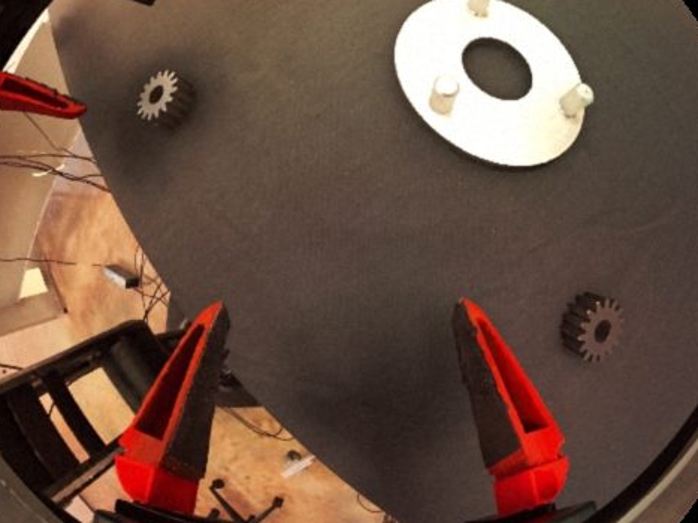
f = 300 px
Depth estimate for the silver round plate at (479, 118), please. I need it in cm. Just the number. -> 15.3
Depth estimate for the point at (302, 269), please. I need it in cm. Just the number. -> 18.4
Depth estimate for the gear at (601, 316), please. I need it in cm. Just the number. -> 13.6
